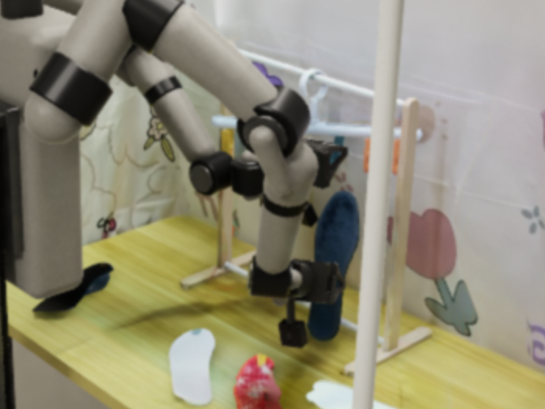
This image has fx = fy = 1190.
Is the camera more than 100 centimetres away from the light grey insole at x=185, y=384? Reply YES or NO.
YES
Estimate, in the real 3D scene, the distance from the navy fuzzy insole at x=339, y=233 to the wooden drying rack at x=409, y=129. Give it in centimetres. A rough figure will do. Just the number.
24
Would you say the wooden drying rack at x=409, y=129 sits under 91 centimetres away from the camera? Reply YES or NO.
NO
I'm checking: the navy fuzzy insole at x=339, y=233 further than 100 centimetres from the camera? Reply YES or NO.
YES
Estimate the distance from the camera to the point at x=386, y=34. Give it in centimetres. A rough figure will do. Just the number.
123
